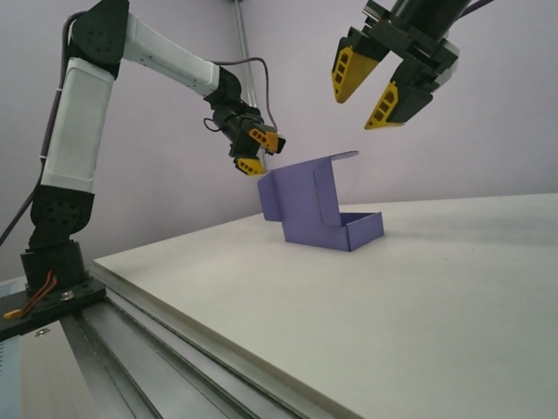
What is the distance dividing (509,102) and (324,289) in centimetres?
68.5

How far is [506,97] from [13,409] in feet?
3.011

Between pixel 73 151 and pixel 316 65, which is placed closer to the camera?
pixel 73 151

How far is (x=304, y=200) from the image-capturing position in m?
0.385

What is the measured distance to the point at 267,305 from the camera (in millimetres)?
229

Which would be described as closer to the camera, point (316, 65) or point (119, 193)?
point (119, 193)

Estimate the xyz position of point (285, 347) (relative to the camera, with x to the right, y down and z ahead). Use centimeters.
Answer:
(0.5, 10.0, 16.8)

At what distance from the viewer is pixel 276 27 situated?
927 mm

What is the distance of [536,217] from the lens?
36.6 centimetres

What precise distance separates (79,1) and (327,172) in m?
0.844

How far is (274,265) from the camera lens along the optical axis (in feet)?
1.115

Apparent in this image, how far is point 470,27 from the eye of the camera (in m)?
0.574

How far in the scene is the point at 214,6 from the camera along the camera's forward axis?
0.949 metres

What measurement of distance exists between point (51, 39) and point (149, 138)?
0.298 metres

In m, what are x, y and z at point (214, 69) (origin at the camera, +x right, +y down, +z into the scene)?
(-0.140, -0.307, 0.507)

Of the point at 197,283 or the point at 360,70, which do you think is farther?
the point at 197,283

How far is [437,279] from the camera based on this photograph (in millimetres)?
229
